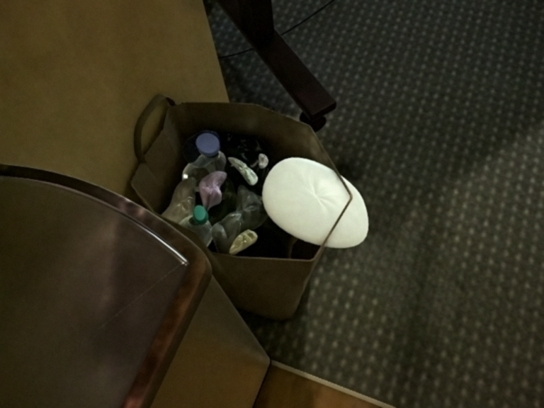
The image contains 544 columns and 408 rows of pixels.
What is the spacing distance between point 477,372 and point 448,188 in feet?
1.31

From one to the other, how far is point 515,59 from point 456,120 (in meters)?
0.25

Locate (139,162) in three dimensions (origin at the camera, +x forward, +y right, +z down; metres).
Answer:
(0.742, -0.208, -0.065)

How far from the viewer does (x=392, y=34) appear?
1.28 meters

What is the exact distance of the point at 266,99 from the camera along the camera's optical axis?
1224 millimetres

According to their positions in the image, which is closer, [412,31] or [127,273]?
[127,273]

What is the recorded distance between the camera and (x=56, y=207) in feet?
1.27

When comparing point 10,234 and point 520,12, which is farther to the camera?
point 520,12

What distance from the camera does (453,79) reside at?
1204 millimetres

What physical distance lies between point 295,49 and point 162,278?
105.6cm

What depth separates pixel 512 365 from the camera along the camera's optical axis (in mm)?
916

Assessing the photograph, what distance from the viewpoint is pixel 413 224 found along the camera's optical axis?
3.450 ft

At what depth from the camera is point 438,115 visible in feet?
3.82

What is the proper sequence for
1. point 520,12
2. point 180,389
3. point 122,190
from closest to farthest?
point 180,389
point 122,190
point 520,12

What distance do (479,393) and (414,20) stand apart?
3.108ft

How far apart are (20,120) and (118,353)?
11.53 inches

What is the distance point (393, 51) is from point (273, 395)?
0.90 meters

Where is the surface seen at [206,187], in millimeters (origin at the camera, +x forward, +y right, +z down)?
(743, -103, -26)

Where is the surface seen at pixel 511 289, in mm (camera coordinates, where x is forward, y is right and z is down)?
(976, 492, 176)

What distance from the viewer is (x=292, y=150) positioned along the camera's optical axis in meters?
0.82

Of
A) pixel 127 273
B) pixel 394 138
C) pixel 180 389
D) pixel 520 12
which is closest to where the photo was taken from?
pixel 127 273

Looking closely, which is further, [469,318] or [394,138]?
[394,138]

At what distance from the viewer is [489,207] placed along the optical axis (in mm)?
1053
